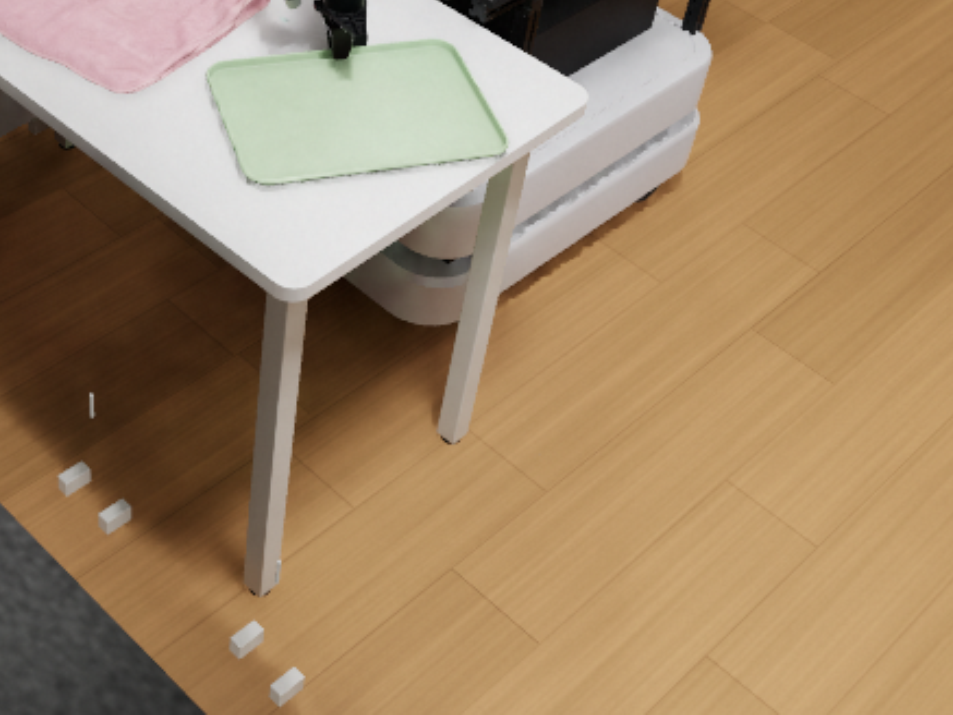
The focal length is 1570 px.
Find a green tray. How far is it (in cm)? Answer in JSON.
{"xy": [406, 88], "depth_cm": 221.2}
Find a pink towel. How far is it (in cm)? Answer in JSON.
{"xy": [101, 29], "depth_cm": 224.1}
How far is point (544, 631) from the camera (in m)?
2.474
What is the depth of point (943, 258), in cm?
319.1
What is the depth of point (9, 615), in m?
2.412
